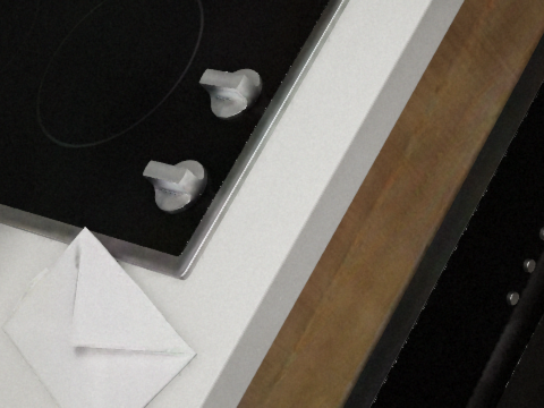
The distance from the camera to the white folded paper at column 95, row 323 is 991 mm.
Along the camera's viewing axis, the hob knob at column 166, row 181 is 1004 mm out.
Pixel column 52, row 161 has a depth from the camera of 1122 mm.
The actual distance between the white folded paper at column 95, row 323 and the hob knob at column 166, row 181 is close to 105 mm.
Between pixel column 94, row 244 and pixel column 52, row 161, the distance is 112 mm.
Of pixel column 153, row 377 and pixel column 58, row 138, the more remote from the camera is pixel column 58, row 138.
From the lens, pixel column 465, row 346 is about 1081 mm away.
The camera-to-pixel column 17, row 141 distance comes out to 1162 mm.
